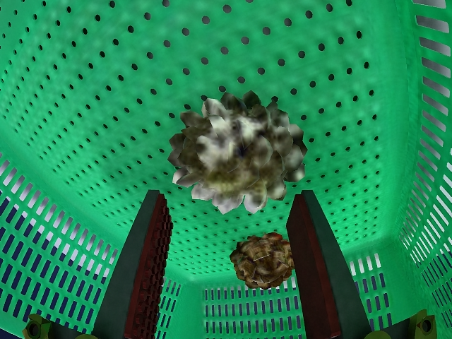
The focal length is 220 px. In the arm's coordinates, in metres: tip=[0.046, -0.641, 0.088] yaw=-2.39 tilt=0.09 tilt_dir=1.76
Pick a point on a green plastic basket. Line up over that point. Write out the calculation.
Green plastic basket: pixel (404, 109)
Where the gripper would land: (231, 184)
Offset right in the image ≈ 0.071 m
Offset up in the image ≈ 0.048 m
Image right, in the arm's axes = (cos(yaw), sin(yaw)) = (cos(-2.39), sin(-2.39)) = (-0.731, -0.683)
Image up, in the arm's axes = (-sin(yaw), cos(yaw)) = (0.683, -0.731)
Move = offset right · image right + offset up · image up = 0.071 · (-0.731, -0.683) + 0.048 · (0.683, -0.731) = (-0.019, -0.084) m
Goal = tip + move = (0.046, -0.641) + (-0.019, -0.084) = (0.027, -0.725) m
Length of the move = √((-0.019)² + (-0.084)²) = 0.086 m
Lined up to begin with (within 0.02 m)? 0.086 ≥ 0.02, so no
